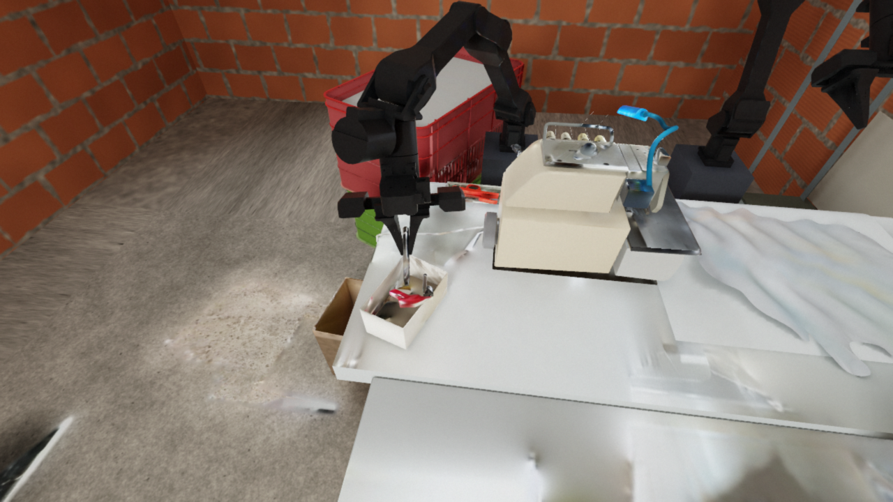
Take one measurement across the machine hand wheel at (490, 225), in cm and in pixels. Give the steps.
Physical span ≈ 6.4 cm
Edges: (489, 248), (492, 212)
Span in pixels = √((492 − 489)² + (248 − 212)²) = 36 px
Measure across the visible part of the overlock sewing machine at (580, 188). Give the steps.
Physical span ≈ 31.7 cm
Edges: (501, 182), (674, 197)
Span in pixels = √((674 − 501)² + (197 − 182)²) = 174 px
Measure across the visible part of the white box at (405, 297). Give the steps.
Physical span ≈ 14.4 cm
Edges: (377, 336), (430, 264)
Span in pixels = √((430 − 377)² + (336 − 264)²) = 89 px
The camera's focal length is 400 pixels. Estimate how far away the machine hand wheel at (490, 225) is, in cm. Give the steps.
Distance from the camera = focal length × physical span / span in pixels = 400 × 6.4 / 36 = 71.1 cm
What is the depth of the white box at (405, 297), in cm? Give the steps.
Distance from the camera = focal length × physical span / span in pixels = 400 × 14.4 / 89 = 64.7 cm
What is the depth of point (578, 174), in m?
0.603
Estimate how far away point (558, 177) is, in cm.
61.0
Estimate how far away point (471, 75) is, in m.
1.292
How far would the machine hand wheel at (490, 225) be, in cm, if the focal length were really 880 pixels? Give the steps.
Distance from the camera = focal length × physical span / span in pixels = 880 × 6.4 / 36 = 156.4 cm
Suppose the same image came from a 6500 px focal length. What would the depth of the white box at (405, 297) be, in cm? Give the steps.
Distance from the camera = focal length × physical span / span in pixels = 6500 × 14.4 / 89 = 1051.7 cm
